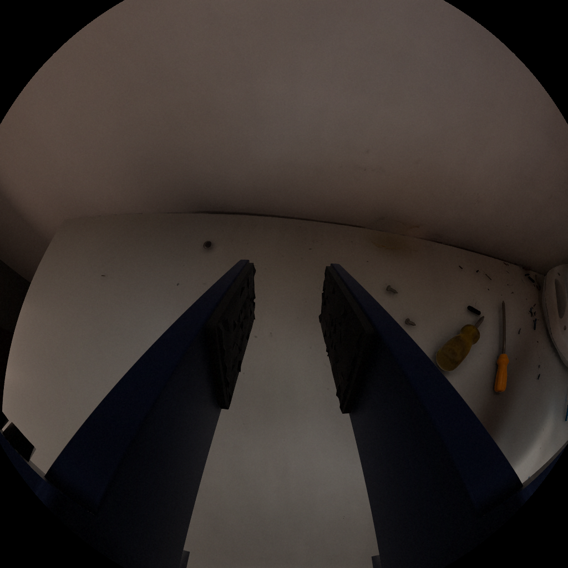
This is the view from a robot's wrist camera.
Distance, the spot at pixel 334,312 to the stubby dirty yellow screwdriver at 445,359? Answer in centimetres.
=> ~18.9cm
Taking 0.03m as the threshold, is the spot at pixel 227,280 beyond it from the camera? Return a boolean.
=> True
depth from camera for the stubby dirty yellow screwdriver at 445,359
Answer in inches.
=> ~6.8in
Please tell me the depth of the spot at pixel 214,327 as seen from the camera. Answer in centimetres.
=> ~4.1cm
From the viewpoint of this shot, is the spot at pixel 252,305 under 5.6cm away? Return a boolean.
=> False
